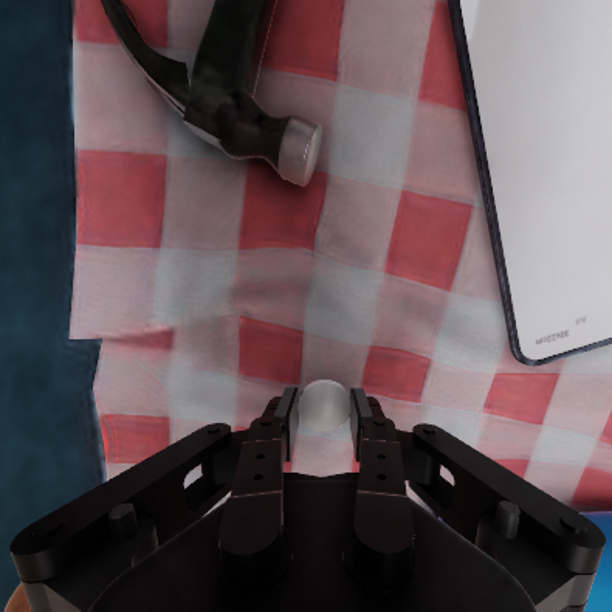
If I drew a straight line from the white round disc located at (326, 398) to the point at (265, 380), how long would it be (m)? Roughly is fine. About 0.05 m.
Depth-wise, the point at (34, 13) or the point at (477, 37): which comes first? The point at (477, 37).
So how far away from us is the white round disc located at (326, 398) in this picture (m)? Roughly is fine. About 0.14 m.
Find the depth of the point at (553, 206). Report lengths in m. Roughly is fine. About 0.15 m.
From the camera, how far is the point at (265, 380) (m)? Roughly is fine. About 0.18 m.
Estimate depth: the point at (381, 62). Report lengths in m. Roughly is fine. About 0.16 m.
Estimate depth: the point at (366, 595). Report lengths in m. Roughly is fine. About 0.04 m.
